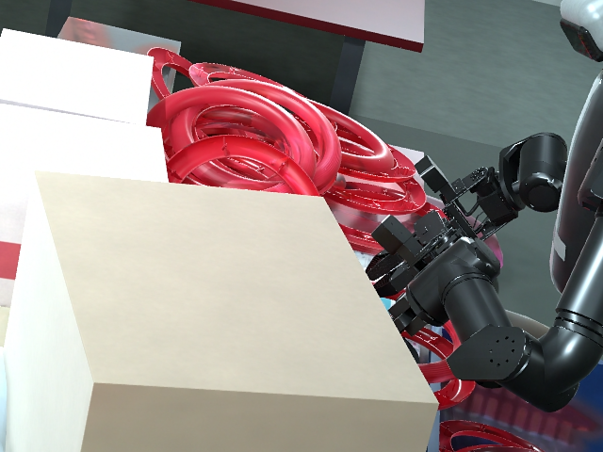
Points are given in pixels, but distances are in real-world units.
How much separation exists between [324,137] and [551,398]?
3.303ft

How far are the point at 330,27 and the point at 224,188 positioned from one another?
93.63 inches

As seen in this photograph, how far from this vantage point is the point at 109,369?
6.331 ft

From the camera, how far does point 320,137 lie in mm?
3482

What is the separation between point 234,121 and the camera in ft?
11.692

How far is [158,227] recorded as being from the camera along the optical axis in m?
2.244

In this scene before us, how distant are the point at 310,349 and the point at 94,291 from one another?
234 mm

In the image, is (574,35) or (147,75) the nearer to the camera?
(574,35)

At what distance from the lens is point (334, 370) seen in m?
2.026

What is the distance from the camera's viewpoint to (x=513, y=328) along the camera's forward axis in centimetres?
258.2

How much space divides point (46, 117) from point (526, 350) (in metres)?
0.915

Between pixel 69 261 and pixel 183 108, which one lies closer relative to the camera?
pixel 69 261

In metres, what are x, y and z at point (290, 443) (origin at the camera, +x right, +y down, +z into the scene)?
(-0.011, 0.219, 1.989)

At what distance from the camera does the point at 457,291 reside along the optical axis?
2.745m

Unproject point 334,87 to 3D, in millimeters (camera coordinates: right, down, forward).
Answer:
(81, -338, 4815)

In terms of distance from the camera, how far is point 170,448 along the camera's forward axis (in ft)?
6.420
